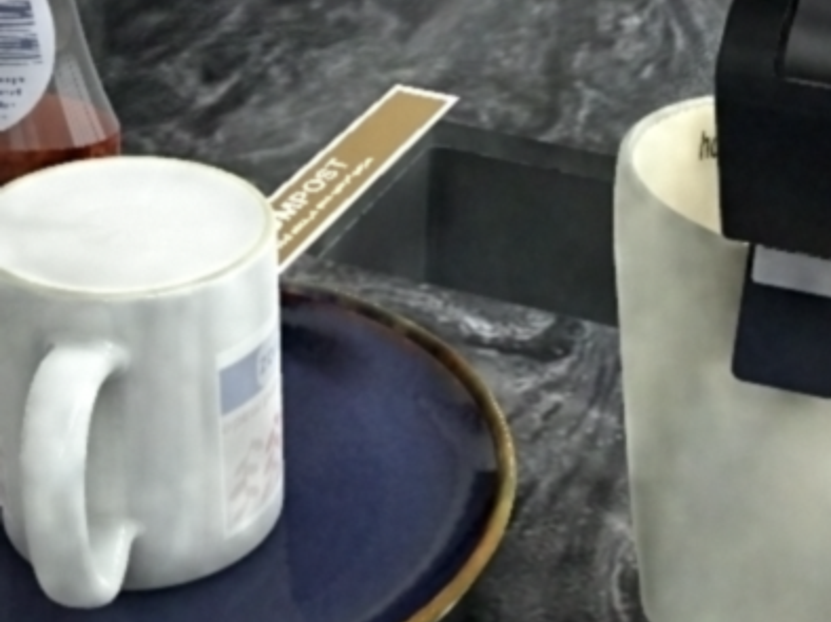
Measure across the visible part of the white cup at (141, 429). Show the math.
Real span ≈ 12.2 cm
Edge pixels: (141, 156), (141, 590)
Apparent span = 590 - 156 = 434 px
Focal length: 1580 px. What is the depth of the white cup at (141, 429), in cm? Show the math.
Depth = focal length * real span / apparent span = 1580 * 12.2 / 434 = 44.4 cm
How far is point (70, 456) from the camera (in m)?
0.371
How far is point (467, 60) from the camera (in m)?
0.802
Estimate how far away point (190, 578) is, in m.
0.441
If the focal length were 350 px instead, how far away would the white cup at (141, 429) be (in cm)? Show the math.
Depth = focal length * real span / apparent span = 350 * 12.2 / 434 = 9.8 cm
